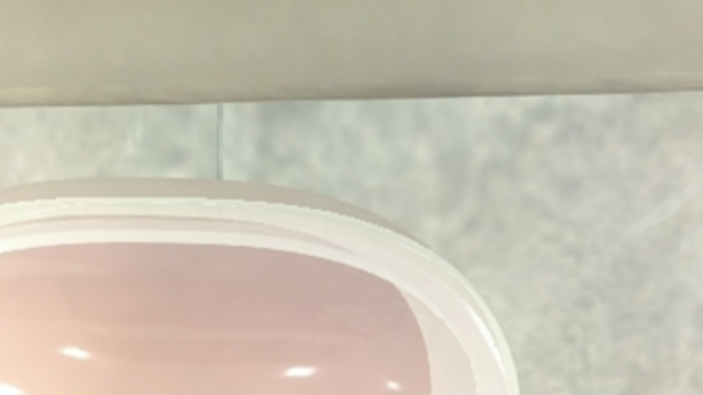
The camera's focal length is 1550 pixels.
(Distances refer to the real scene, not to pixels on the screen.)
The distance separating the spot at column 692, row 37 and the spot at column 126, row 86 is roughly 6.8 cm.
The range from the camera to the spot at column 126, row 86 is 18.1 cm.
The spot at column 289, row 14 has a depth from the camera of 18.5 cm.
